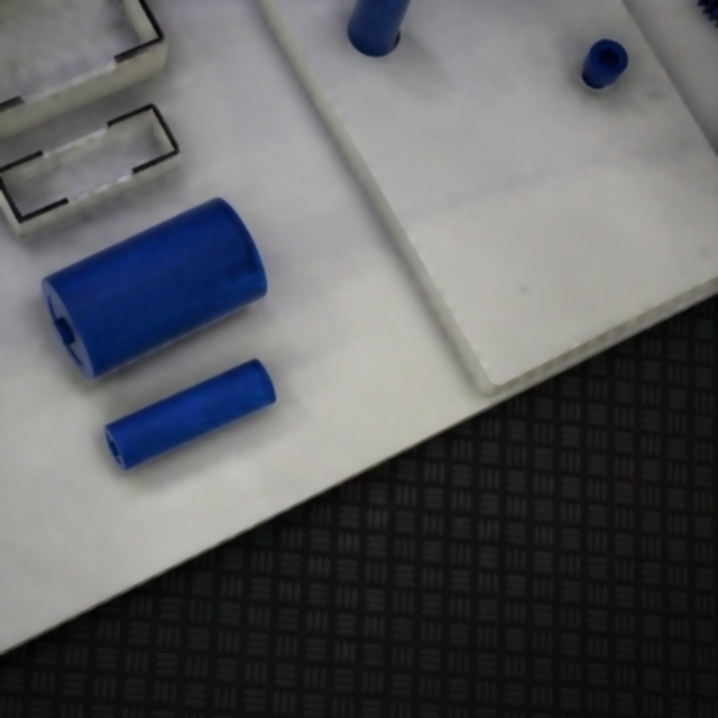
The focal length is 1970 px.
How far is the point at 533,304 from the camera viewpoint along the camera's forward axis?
605 mm

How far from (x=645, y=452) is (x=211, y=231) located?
0.155 m

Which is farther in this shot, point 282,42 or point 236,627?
point 282,42

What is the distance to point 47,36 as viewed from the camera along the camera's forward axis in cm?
61.8

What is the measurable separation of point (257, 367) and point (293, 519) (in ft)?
0.157

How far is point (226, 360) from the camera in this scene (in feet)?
1.959

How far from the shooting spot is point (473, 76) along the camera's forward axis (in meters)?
0.626

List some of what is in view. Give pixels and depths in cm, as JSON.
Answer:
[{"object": "small blue fastener", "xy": [598, 73], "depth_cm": 61.8}, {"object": "thick blue cylinder", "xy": [121, 295], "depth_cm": 56.3}, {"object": "thin blue cylinder", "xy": [157, 422], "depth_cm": 57.2}]

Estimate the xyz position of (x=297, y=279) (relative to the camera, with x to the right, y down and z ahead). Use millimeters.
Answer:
(-19, -24, 609)

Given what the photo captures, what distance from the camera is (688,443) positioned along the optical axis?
2.040ft

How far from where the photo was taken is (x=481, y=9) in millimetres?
634

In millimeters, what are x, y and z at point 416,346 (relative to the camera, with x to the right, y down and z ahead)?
(18, -4, 609)

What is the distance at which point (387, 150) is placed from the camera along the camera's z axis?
61.3 centimetres

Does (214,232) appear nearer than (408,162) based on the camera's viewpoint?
Yes

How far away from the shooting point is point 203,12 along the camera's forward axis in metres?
0.631

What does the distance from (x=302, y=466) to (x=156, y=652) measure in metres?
0.070

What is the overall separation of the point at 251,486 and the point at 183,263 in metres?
0.070
